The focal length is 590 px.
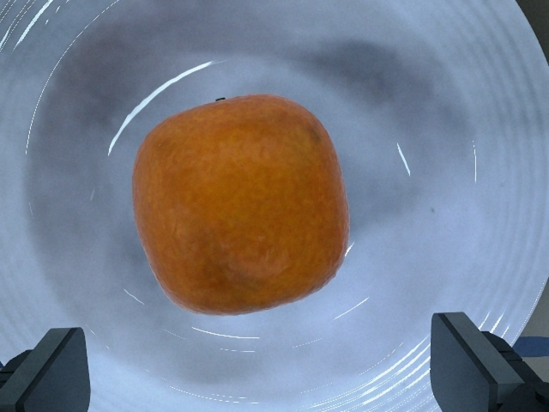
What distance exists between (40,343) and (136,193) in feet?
0.21

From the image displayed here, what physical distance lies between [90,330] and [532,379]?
6.34 inches

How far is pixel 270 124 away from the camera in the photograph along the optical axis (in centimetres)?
17.5

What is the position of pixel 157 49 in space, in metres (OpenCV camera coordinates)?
(-0.043, -0.058, 0.220)

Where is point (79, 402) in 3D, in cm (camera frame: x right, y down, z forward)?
(-4.6, 4.6, 13.9)

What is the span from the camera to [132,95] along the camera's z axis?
22.7 centimetres

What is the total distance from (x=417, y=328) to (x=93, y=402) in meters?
0.13

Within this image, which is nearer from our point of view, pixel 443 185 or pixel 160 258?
pixel 160 258

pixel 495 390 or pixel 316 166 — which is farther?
pixel 316 166

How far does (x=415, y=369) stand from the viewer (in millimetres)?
226

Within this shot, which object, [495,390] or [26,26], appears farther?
[26,26]

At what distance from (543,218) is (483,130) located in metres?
0.04

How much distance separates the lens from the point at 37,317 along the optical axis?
8.63 inches

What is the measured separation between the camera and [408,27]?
20.0 centimetres

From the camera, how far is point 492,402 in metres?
0.11

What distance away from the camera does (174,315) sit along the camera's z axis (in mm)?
246

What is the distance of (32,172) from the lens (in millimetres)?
210

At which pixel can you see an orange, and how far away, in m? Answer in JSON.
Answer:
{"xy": [240, 220], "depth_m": 0.170}
